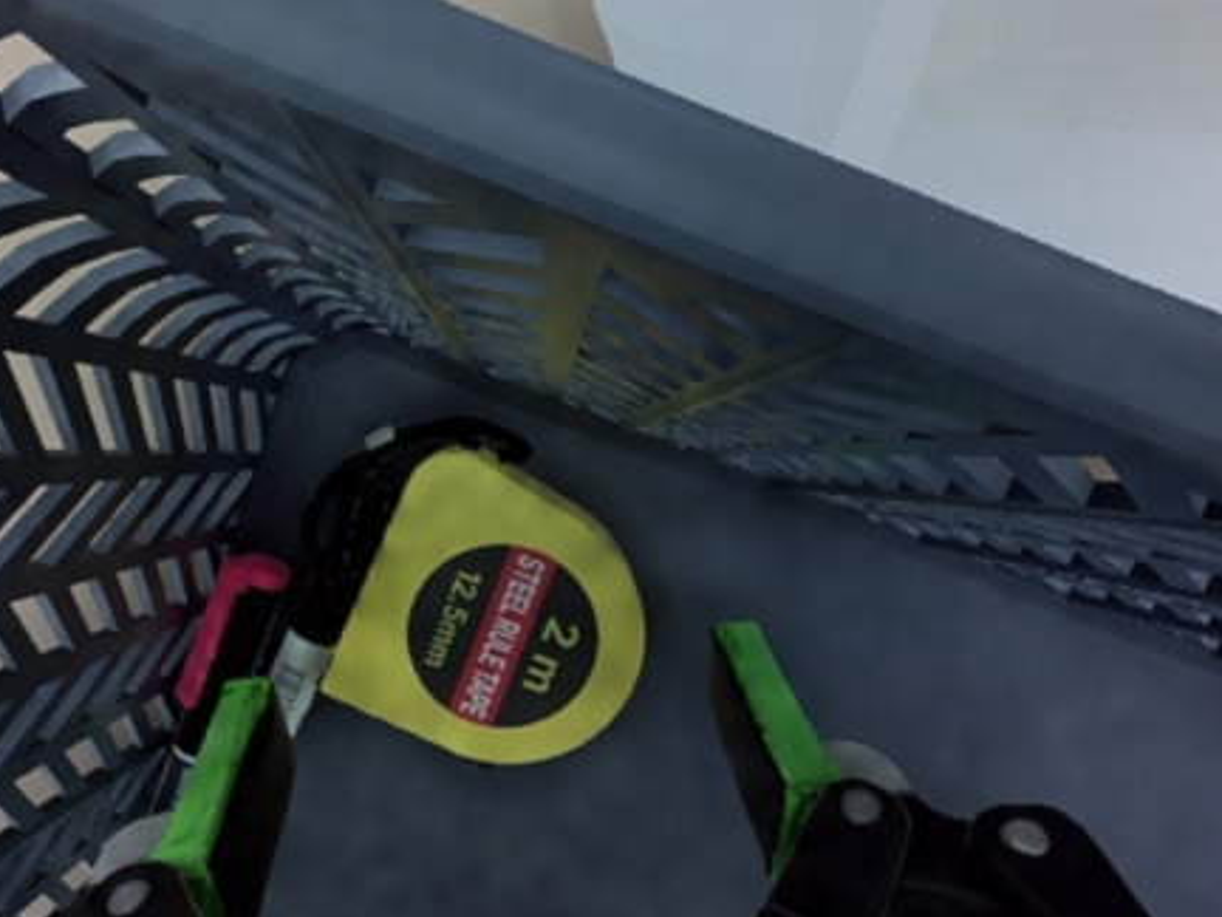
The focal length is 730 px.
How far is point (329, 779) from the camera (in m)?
0.174
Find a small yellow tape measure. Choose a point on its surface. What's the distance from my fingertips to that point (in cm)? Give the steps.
Where the fingertips would meet: at (497, 650), depth: about 15.1 cm
Small yellow tape measure: at (502, 660), depth: about 14.6 cm
Ahead = object depth - fingertip depth = 14.6 - 15.1 = -0.5 cm
Right of the fingertips: about 0.1 cm
Down from the fingertips: about 0.1 cm
Straight-line distance = sqrt(ahead^2 + right^2 + down^2) = sqrt((-0.5)^2 + 0.1^2 + 0.1^2) = 0.5 cm
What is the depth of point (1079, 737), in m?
0.165
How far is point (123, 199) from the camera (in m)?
0.079
